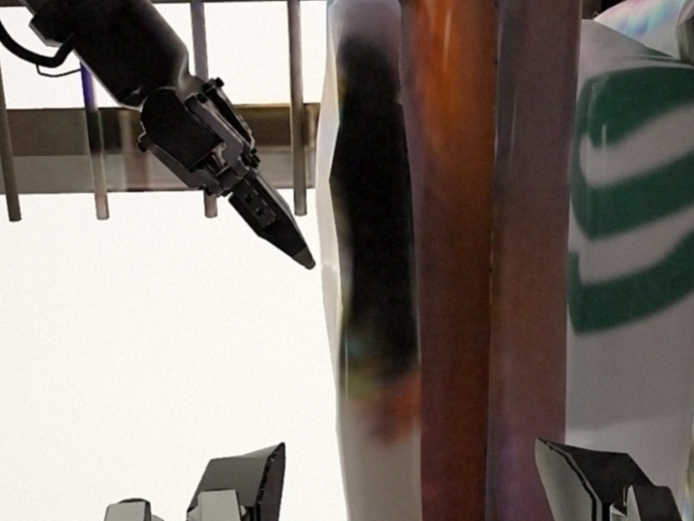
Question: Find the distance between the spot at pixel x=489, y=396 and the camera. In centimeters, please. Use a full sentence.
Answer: Looking through the camera, the spot at pixel x=489, y=396 is about 37.3 centimeters away.

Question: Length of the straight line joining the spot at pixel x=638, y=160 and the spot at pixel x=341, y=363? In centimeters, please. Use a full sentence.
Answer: distance from the spot at pixel x=638, y=160 to the spot at pixel x=341, y=363 is roughly 11.4 centimeters

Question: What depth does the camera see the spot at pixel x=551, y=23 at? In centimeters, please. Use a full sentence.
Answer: The spot at pixel x=551, y=23 appears at a camera distance of 32.6 centimeters.

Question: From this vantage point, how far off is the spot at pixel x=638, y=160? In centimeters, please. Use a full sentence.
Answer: From the viewpoint of this photo, the spot at pixel x=638, y=160 is 33.3 centimeters away.

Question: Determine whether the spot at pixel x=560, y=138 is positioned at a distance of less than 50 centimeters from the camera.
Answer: yes

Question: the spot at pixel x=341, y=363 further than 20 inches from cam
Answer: no

